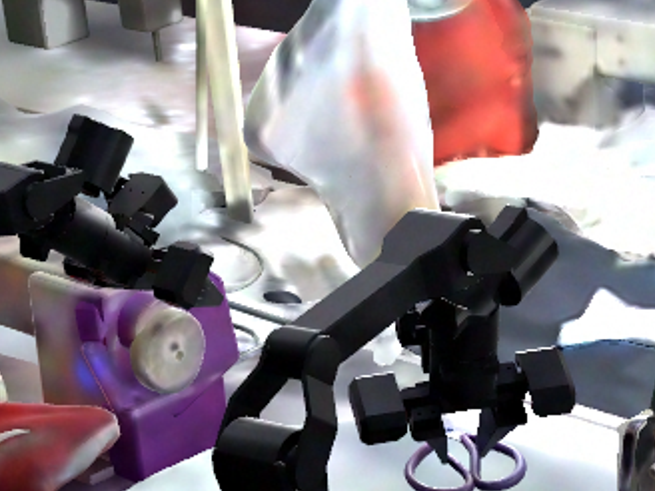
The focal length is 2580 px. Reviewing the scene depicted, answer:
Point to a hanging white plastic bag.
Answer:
(312, 100)

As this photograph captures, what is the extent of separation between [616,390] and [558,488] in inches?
14.85

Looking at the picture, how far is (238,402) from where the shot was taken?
1972 millimetres

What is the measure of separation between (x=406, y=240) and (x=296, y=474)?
0.242 meters

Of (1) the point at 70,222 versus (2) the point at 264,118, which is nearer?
(1) the point at 70,222

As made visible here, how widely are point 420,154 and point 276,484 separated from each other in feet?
3.249

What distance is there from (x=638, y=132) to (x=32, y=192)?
1.417 meters

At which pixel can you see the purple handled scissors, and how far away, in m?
(490, 486), 2.191 m

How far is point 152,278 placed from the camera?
264.0 centimetres

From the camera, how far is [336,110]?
2.808 metres

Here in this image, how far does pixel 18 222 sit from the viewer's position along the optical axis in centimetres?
241.8

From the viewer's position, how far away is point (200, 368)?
9.462 ft

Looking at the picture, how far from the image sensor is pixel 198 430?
9.517ft

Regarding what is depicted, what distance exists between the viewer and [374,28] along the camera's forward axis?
279.8 centimetres

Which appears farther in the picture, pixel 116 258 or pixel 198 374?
pixel 198 374

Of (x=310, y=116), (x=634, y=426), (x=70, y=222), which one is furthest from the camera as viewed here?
(x=310, y=116)

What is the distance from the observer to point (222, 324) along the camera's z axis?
289.1cm

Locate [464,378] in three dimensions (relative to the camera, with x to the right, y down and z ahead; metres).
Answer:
(0.113, 0.110, 2.136)

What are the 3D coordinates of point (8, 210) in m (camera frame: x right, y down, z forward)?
(-0.297, -0.033, 2.408)
